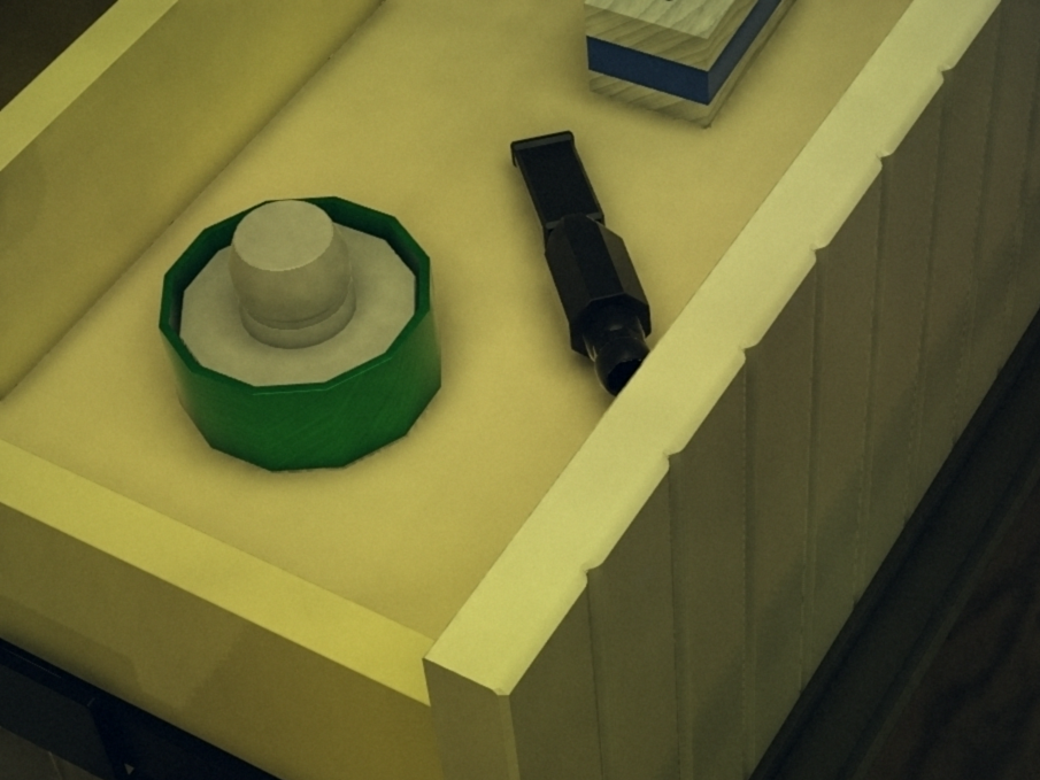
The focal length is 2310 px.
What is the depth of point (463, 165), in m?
0.62
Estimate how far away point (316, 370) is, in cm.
53.9
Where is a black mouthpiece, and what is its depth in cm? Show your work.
Position in the image: (590, 316)
Edge pixels: (547, 275), (626, 247)
Span in pixels = sqrt((626 - 547)^2 + (275 - 247)^2) = 84 px
True span ≈ 2.1 cm
Distance from the camera = focal length * true span / span in pixels = 2310 * 2.1 / 84 = 57.8 cm
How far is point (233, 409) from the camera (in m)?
0.54
